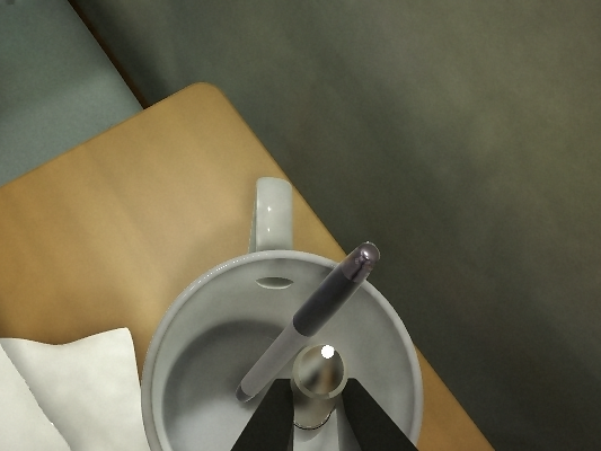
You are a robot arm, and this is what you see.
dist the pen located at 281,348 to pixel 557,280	20.2 cm.
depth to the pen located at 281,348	24.2 cm.
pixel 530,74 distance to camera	30.8 cm.
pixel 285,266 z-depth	21.7 cm.
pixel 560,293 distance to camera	37.1 cm.
